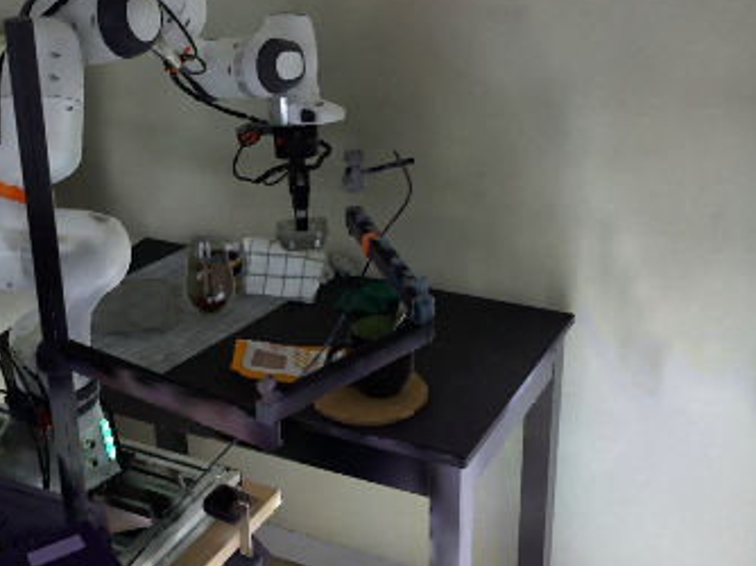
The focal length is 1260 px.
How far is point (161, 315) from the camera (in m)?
2.258
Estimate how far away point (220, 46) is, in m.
2.031
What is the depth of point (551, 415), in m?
2.217
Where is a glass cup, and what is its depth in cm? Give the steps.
Location: (209, 290)
Endpoints: (209, 242), (209, 316)
Span in the image = 316 - 242 = 74 px
Real span ≈ 13.4 cm
Depth = focal length * real span / span in the image = 1260 * 13.4 / 74 = 228.2 cm
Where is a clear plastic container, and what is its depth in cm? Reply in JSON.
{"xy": [286, 238], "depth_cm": 209.3}
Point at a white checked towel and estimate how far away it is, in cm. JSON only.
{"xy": [265, 272], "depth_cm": 232.1}
